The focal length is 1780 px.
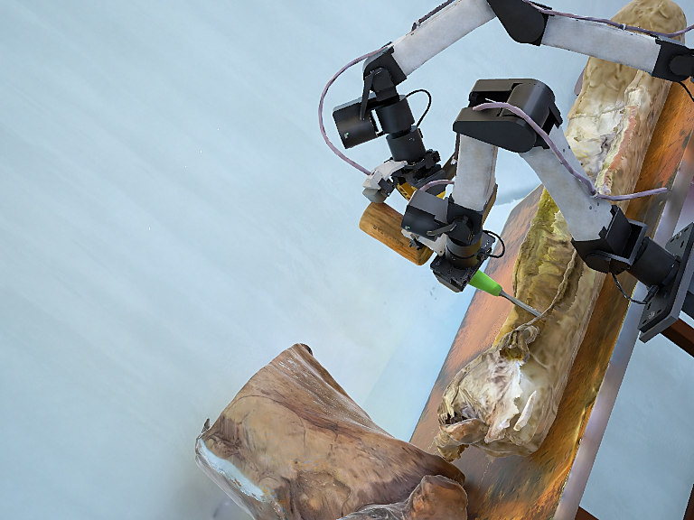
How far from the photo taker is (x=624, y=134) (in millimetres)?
3140

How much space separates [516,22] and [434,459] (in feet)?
2.398

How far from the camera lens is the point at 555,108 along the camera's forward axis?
2.570 meters

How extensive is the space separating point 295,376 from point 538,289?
0.437 m

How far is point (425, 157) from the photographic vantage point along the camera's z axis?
117.93 inches

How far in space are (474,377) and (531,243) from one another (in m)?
0.433

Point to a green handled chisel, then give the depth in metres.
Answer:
[482,283], 2.963 metres

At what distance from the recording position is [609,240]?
2654 mm

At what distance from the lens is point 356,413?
2.997 metres

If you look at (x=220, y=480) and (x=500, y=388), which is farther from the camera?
(x=220, y=480)

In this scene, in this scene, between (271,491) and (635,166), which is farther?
(635,166)

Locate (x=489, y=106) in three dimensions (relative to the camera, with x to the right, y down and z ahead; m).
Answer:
(0.202, -0.218, 2.539)

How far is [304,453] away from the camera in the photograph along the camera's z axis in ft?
9.423

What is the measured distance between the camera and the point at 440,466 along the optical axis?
2.928 metres

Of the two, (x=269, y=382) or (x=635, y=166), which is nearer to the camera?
(x=269, y=382)

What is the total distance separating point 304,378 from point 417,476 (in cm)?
25.8

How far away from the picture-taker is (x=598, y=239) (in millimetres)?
2655

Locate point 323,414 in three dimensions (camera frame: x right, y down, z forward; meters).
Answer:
(-0.039, 0.253, 2.917)
